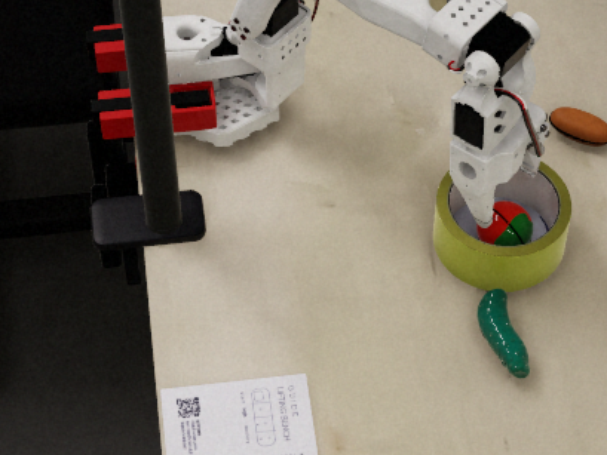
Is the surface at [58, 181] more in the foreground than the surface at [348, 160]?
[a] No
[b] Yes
a
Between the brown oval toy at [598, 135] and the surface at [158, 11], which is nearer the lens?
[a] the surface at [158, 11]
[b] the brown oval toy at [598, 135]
a
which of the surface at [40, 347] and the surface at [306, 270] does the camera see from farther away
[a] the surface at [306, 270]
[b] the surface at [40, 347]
b
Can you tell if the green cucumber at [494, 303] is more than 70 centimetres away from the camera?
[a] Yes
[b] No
a
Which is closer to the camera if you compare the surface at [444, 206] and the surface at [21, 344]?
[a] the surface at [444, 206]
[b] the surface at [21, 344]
a
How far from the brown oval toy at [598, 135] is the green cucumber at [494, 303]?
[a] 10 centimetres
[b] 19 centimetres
b
